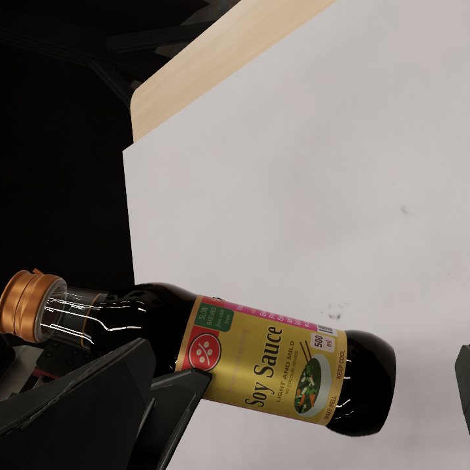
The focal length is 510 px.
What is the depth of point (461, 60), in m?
0.42
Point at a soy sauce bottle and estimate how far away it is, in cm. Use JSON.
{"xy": [344, 369], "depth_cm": 30.0}
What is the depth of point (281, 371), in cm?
29.4
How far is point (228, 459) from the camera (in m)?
0.60
